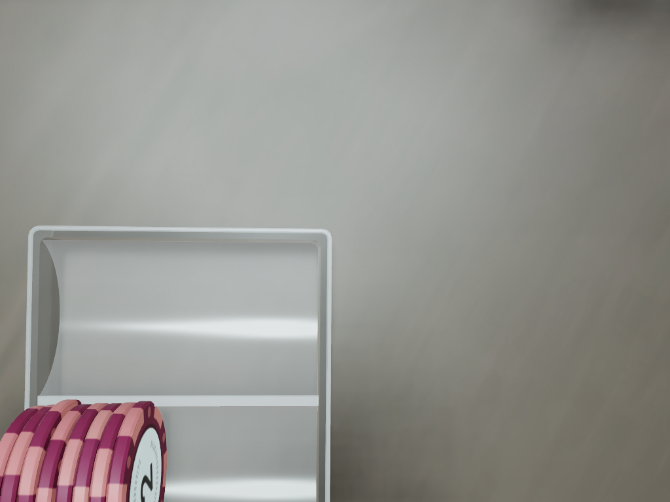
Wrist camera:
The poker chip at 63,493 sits 0.142 m from the camera.
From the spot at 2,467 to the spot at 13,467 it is 0.002 m.
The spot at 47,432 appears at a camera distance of 0.149 m.
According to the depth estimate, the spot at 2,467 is 0.144 m from the camera.
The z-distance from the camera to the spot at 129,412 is 0.156 m.
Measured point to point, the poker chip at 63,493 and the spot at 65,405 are 0.023 m apart.
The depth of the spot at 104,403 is 0.164 m.
